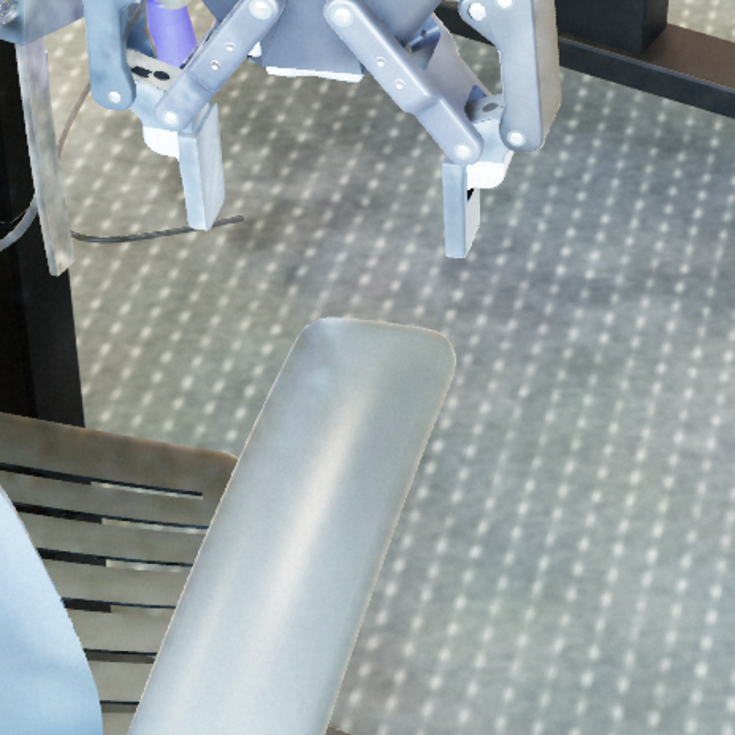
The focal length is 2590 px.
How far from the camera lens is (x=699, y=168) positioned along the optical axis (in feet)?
6.928

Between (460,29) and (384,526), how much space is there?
55.19 inches

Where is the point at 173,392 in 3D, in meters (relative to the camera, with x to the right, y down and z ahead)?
(-0.141, 0.018, 1.887)

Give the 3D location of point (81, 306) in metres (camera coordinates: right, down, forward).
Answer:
(-0.216, -0.046, 1.968)

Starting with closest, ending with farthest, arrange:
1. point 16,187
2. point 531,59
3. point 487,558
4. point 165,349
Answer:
point 531,59 < point 16,187 < point 487,558 < point 165,349

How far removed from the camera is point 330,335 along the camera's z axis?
865 millimetres

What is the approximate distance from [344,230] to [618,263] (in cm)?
21.7

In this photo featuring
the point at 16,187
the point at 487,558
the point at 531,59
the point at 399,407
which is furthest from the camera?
the point at 487,558

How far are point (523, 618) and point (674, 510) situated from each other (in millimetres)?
152

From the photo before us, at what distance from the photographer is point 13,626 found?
2.368 feet

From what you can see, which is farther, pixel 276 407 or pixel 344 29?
pixel 276 407

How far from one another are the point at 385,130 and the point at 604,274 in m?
0.261

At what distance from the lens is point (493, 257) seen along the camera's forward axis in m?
2.016

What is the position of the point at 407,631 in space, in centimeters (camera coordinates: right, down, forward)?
(2.6, 17.3, 169.2)

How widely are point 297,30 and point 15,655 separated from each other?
0.209m

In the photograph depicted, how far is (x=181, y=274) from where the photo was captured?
199.9cm

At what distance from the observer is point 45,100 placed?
1161 mm

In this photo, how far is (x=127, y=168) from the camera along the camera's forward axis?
6.928ft

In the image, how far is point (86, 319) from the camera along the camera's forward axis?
1956 millimetres

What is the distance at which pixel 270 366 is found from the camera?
75.21 inches

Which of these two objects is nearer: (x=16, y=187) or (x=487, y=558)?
(x=16, y=187)

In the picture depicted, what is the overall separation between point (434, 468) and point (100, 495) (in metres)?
0.676
